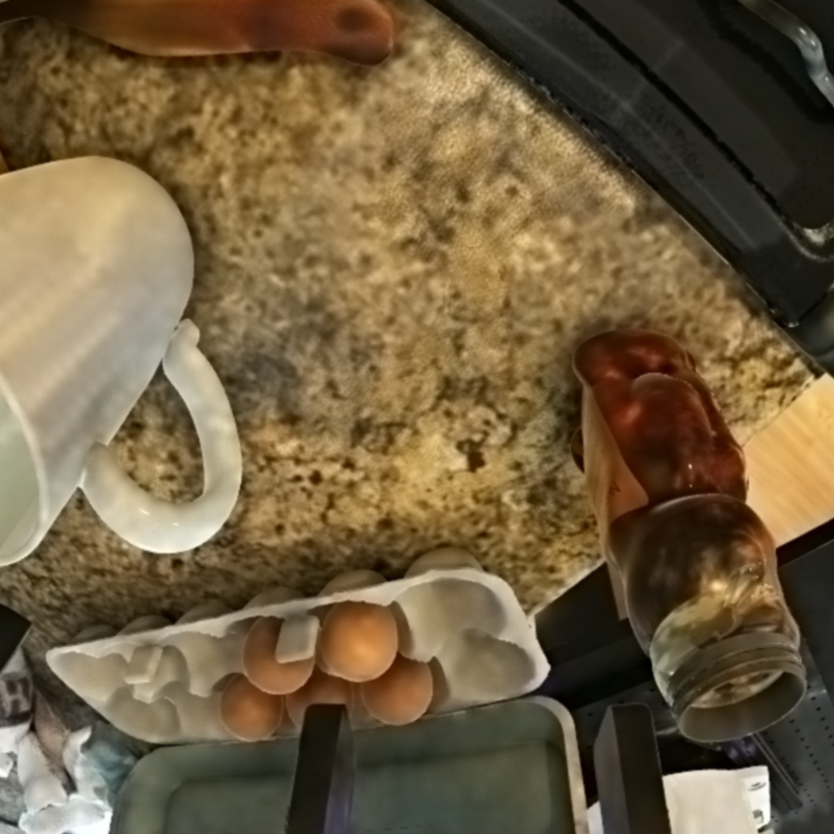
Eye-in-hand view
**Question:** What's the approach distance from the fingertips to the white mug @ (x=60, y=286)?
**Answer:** 6.7 centimeters.

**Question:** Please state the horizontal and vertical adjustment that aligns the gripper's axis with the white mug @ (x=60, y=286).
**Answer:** 9.7 centimeters left / 6.0 centimeters up.

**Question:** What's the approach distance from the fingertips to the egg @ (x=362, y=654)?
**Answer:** 11.1 centimeters.

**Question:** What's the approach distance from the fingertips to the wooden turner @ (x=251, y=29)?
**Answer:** 14.8 centimeters.

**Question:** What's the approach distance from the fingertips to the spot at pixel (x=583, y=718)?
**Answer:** 19.4 centimeters.

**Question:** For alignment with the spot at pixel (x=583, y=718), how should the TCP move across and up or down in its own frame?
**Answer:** 9.4 centimeters right / 32.9 centimeters down.

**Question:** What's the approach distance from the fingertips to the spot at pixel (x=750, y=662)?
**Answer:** 1.6 centimeters.

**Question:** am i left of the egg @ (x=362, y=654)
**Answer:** Nope.

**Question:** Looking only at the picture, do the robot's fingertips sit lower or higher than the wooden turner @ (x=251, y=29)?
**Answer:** Lower.

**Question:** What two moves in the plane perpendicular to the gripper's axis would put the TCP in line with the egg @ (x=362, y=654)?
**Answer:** 4.4 centimeters left / 13.0 centimeters down.

